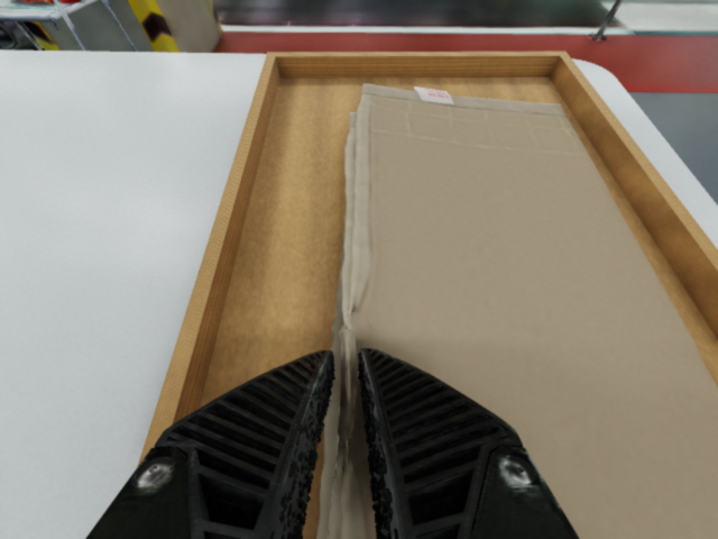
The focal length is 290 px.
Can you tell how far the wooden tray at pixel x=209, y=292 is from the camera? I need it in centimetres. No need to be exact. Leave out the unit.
13
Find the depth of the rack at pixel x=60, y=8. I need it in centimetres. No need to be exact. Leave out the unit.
114
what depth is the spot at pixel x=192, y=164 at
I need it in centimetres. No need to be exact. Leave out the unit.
21
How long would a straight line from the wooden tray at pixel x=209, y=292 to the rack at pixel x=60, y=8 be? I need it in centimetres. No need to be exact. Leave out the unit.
184
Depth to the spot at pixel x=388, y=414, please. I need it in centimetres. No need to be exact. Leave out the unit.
6
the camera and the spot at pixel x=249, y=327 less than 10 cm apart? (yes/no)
No.
